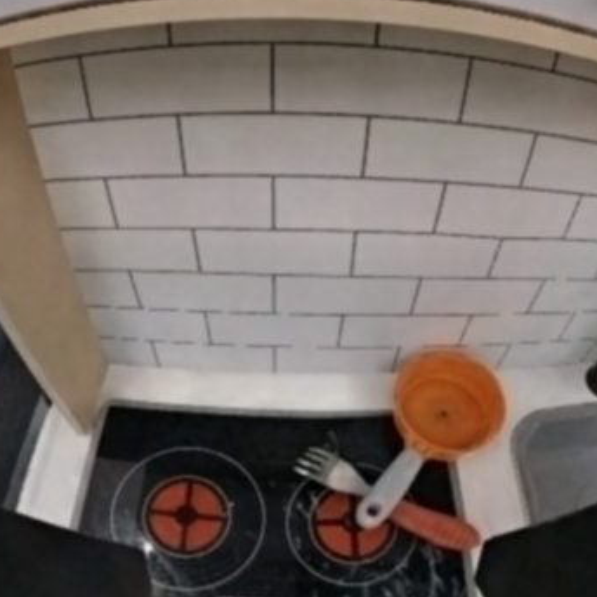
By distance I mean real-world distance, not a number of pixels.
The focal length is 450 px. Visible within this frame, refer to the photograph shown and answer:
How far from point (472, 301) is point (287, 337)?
140 mm

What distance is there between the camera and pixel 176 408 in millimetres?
331

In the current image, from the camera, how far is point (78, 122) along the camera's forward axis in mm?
206

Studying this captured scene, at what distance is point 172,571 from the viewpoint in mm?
243

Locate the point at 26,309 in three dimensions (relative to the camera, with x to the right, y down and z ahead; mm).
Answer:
(-159, 9, 228)

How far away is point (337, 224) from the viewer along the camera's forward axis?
0.847ft

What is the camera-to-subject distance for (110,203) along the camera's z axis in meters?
0.245

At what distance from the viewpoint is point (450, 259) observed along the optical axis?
0.278 metres

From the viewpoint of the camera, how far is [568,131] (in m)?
0.209

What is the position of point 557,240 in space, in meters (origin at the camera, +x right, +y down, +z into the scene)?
(0.177, -0.037, 0.266)

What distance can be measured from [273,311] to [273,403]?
0.081 meters

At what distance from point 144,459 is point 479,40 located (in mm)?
337

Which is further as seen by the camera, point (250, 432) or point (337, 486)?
point (250, 432)

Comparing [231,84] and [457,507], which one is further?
[457,507]

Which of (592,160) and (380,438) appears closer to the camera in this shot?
(592,160)

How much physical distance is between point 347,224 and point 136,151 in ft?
0.420

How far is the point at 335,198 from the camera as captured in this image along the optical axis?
245mm

